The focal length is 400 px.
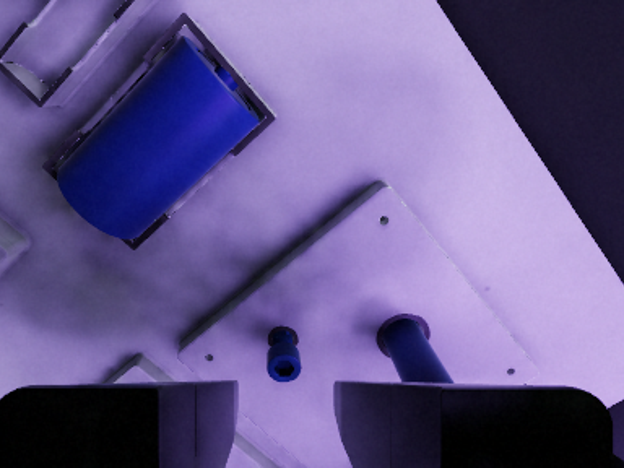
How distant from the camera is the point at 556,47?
148 mm

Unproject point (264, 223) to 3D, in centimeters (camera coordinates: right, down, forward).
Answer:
(-1.9, -0.4, 15.3)

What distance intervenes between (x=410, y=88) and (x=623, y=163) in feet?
0.301

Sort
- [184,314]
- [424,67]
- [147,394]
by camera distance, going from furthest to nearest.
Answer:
[184,314] → [424,67] → [147,394]

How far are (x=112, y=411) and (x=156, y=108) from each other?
77mm

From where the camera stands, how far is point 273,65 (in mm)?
134

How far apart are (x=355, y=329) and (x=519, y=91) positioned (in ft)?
0.353

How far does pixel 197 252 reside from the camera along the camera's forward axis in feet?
0.507

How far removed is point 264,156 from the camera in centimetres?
14.4

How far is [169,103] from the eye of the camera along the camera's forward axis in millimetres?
104

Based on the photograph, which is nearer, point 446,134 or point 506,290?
point 446,134

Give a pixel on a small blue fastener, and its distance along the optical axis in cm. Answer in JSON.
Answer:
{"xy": [283, 359], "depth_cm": 14.3}

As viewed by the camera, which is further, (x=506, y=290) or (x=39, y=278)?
(x=506, y=290)

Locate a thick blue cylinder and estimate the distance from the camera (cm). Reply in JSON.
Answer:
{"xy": [147, 138], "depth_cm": 10.6}

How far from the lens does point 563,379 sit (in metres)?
0.193

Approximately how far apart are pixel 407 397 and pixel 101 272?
12.8cm

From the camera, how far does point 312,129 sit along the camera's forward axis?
5.62 inches

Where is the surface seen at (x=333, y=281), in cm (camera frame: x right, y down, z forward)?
(0.8, 1.9, 15.5)

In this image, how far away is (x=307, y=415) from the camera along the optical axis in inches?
6.95
